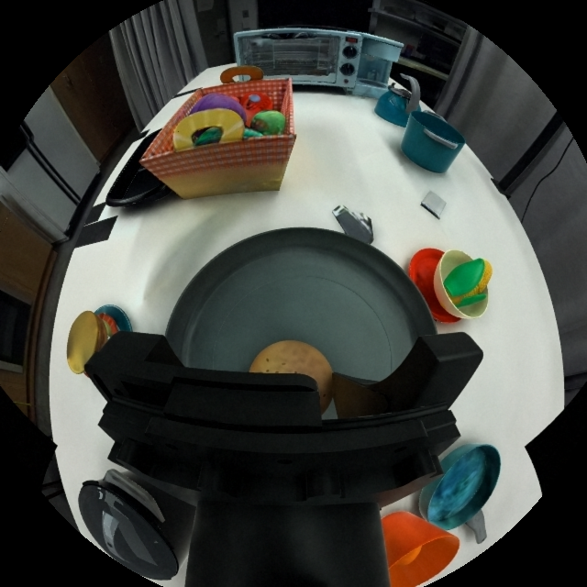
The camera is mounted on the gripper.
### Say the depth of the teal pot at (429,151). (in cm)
27.2 cm.

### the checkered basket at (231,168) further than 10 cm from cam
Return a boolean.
True

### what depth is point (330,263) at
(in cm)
22.9 cm.

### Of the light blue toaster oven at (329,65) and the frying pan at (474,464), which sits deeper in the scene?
The light blue toaster oven.

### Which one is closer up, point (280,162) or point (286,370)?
Point (286,370).

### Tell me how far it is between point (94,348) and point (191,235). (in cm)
17.8 cm.

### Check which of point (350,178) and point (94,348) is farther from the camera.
Point (350,178).

